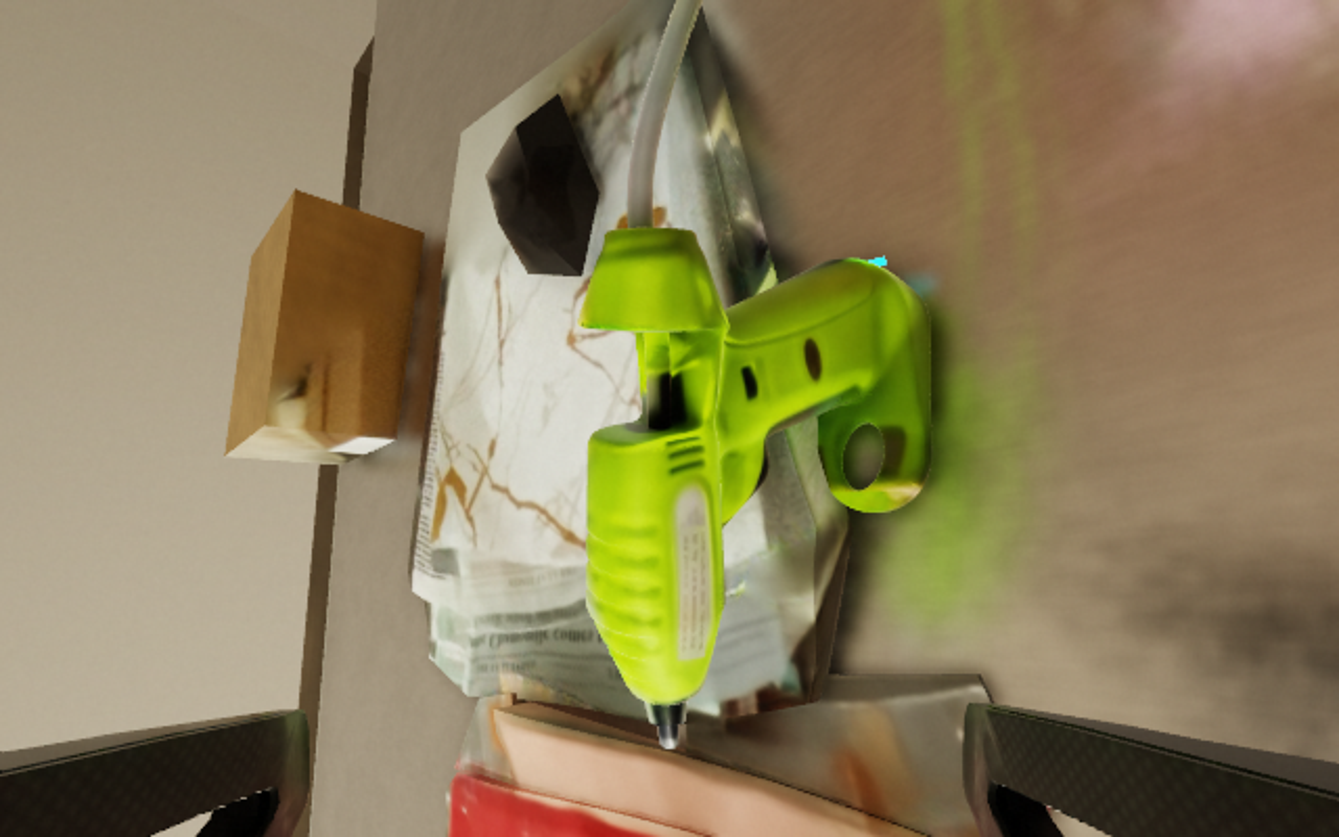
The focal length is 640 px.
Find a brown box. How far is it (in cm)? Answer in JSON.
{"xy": [360, 317], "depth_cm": 60.2}
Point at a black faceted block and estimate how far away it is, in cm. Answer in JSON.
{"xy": [551, 181], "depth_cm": 37.7}
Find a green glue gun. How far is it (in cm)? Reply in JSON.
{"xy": [808, 333], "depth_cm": 21.4}
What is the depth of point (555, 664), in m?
0.386
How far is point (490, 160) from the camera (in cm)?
51.3
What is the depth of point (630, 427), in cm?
18.7
